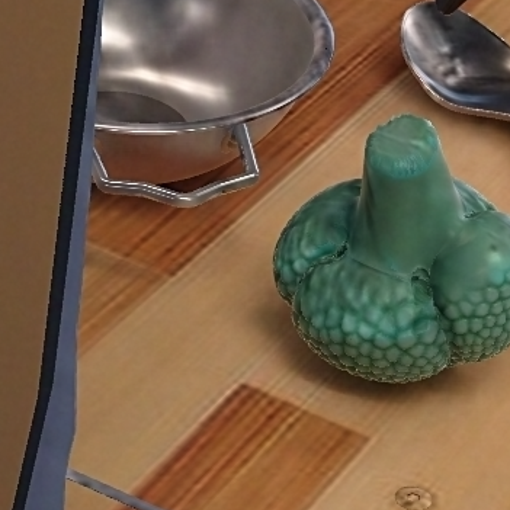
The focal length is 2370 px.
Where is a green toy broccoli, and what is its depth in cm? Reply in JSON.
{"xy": [465, 291], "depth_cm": 45.9}
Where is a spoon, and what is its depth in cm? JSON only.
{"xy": [472, 50], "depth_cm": 59.7}
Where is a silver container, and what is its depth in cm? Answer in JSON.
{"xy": [239, 64], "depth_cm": 57.3}
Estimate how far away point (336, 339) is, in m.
0.466
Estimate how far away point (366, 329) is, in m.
0.462
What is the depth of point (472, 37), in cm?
60.0
